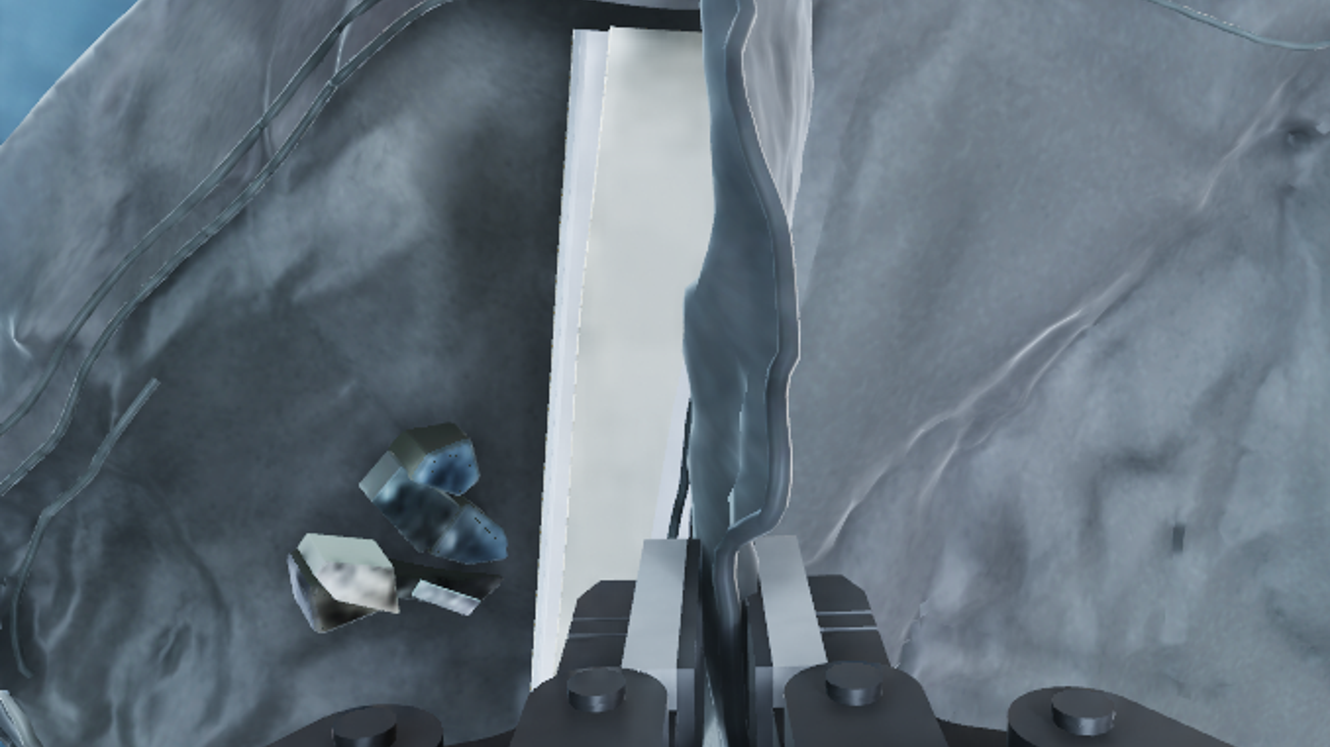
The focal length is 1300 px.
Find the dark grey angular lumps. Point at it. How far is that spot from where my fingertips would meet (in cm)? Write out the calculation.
Where the fingertips would meet: at (722, 639), depth ≈ 14.9 cm
Dark grey angular lumps: at (418, 495), depth ≈ 32.6 cm
Ahead = object depth − fingertip depth = 32.6 − 14.9 = 17.7 cm
Right of the fingertips ≈ -8.0 cm
Down from the fingertips ≈ 0.8 cm
Distance = √(ahead² + right² + down²) = √(17.7² + (-8.0)² + 0.8²) = 19.4 cm
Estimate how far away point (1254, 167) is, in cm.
35.1
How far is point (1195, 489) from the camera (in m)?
0.360
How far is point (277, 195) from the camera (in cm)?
30.2
